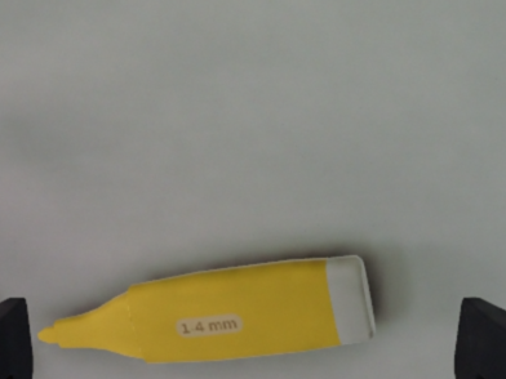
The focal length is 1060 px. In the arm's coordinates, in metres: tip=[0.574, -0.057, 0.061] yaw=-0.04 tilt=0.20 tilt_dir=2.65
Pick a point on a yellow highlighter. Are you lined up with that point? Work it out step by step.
Yellow highlighter: pixel (225, 326)
Where the gripper would land: (321, 116)
Error right in the image ≈ -0.024 m
Error up in the image ≈ -0.060 m
Image right, in the arm's axes = (cos(yaw), sin(yaw)) = (cos(-0.04), sin(-0.04)) = (0.999, -0.040)
Image up, in the arm's axes = (-sin(yaw), cos(yaw)) = (0.040, 0.999)
Move = error right * image right + error up * image up = -0.024 * (0.999, -0.040) + (-0.060) * (0.040, 0.999) = (-0.026, -0.059) m
Goal = tip + move = (0.574, -0.057) + (-0.026, -0.059) = (0.548, -0.116) m
Distance to move = sqrt((-0.026)^2 + (-0.059)^2) = 0.064 m
Lined up (within 0.02 m)? 0.064 >= 0.02, so no
